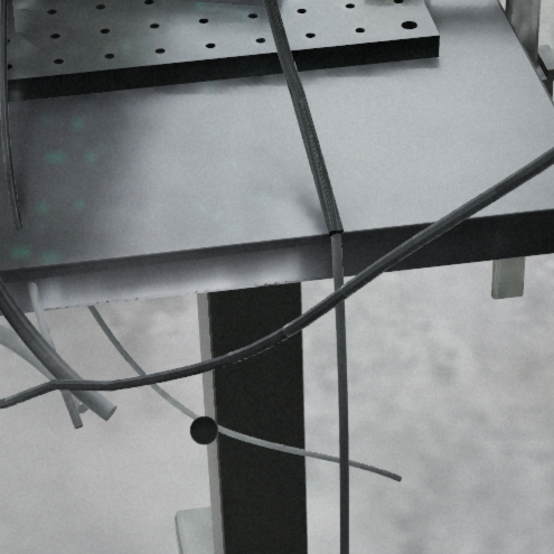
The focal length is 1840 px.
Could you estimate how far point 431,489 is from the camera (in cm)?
187.4

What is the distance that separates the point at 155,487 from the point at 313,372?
0.242 m

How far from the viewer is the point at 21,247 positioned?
2.646 ft

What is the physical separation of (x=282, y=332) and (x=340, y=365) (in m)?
0.193

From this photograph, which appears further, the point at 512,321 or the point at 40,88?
the point at 512,321

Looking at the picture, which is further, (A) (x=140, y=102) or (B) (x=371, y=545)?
(B) (x=371, y=545)

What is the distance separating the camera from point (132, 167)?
0.855m

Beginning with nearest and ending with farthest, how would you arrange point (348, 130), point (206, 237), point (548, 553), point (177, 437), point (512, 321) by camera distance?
point (206, 237) → point (348, 130) → point (548, 553) → point (177, 437) → point (512, 321)

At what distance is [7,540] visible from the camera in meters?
1.826

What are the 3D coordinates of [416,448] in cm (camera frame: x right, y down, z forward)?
(14.5, 17.8, 192.2)

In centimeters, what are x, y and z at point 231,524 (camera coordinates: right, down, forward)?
(-3.2, 17.1, 127.4)

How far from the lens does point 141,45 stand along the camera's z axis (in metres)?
0.918

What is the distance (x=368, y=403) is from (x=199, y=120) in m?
1.121

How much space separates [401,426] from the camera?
194.9 centimetres

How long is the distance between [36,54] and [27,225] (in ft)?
0.423

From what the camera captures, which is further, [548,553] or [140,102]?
[548,553]

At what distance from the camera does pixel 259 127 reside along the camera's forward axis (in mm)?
880

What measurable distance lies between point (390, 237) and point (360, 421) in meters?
1.154

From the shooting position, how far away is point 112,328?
208.6 centimetres

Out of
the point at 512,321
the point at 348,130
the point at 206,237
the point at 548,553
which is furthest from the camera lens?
the point at 512,321

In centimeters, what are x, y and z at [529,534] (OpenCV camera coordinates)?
(24.8, 25.3, 182.3)

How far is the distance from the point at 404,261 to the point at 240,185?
8.3 centimetres

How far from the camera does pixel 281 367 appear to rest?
1.196 metres
